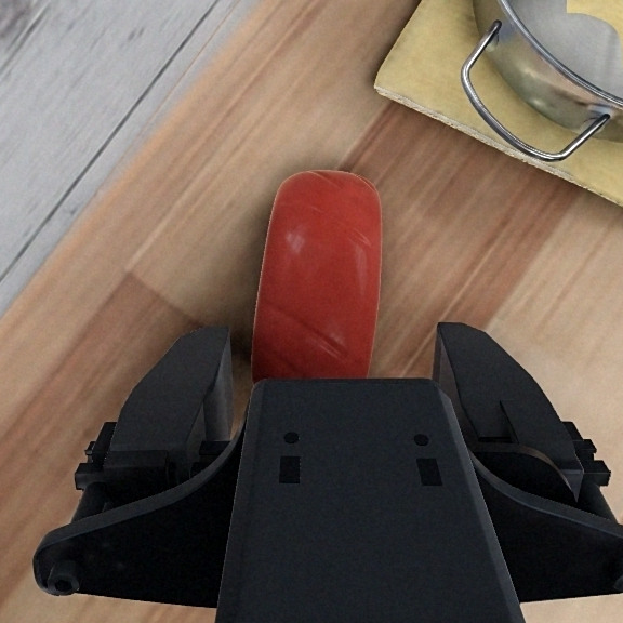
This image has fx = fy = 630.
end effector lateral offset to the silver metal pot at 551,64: right: 5cm
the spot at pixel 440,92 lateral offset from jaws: right: 3cm
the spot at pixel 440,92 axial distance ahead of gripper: 5cm
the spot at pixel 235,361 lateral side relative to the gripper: left
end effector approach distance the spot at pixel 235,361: 1cm
